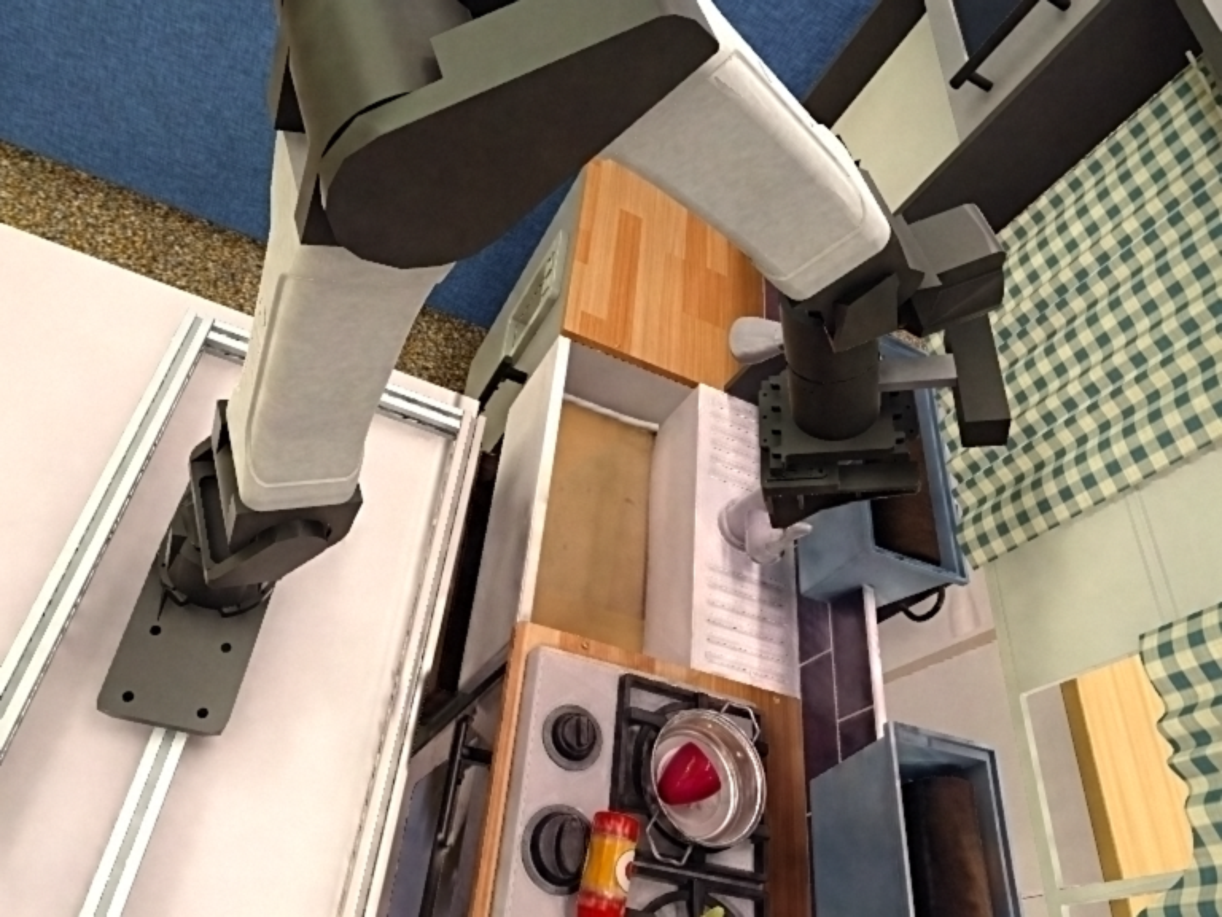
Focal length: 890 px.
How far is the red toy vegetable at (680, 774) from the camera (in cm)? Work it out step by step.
Physical size ≈ 3.6 cm
Edges: (668, 762), (704, 798)
Size in the image = sqrt((704 - 668)^2 + (798 - 762)^2) = 51 px
Depth = focal length * physical size / size in the image = 890 * 3.6 / 51 = 62.8 cm
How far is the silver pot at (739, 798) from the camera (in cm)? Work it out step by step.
Physical size ≈ 9.6 cm
Edges: (694, 708), (709, 846)
Size in the image = sqrt((709 - 694)^2 + (846 - 708)^2) = 139 px
Depth = focal length * physical size / size in the image = 890 * 9.6 / 139 = 61.5 cm
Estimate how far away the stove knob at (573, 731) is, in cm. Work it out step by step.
Physical size ≈ 3.5 cm
Edges: (573, 712), (573, 760)
Size in the image = 760 - 712 = 48 px
Depth = focal length * physical size / size in the image = 890 * 3.5 / 48 = 64.9 cm
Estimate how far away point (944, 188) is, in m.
0.730
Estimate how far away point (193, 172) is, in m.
1.304
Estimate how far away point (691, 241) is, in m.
1.072
